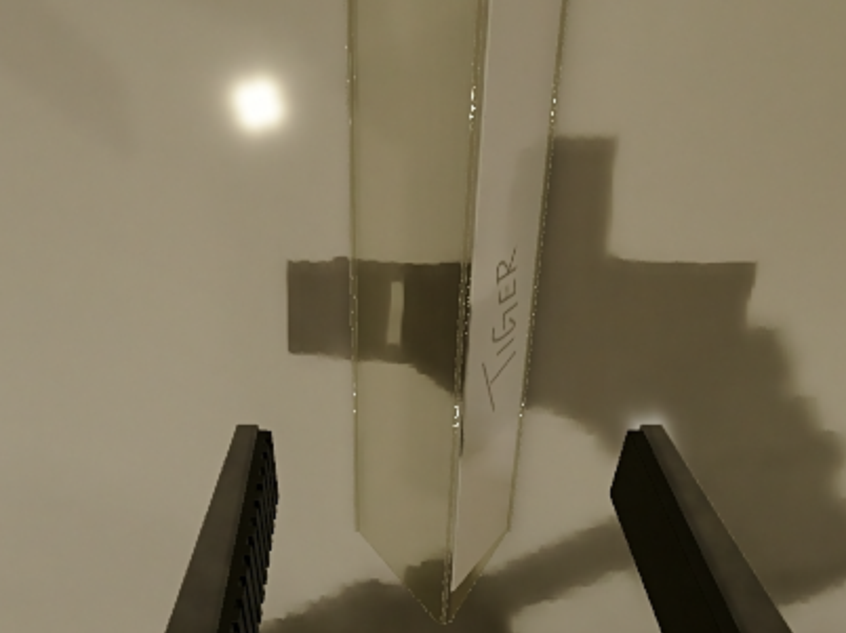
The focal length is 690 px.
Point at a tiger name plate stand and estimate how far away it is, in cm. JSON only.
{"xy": [466, 148], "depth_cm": 16.4}
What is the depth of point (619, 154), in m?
0.210
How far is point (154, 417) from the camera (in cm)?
25.1
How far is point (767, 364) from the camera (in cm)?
24.1
